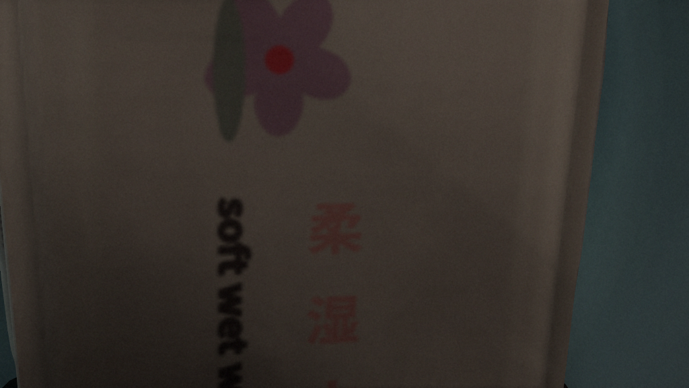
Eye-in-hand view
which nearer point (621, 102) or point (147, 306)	Point (147, 306)
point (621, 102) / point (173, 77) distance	0.12m
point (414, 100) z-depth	0.10m
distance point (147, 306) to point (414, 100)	0.04m
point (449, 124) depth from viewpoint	0.10m
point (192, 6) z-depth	0.09m
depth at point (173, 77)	0.09m
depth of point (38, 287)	0.09m
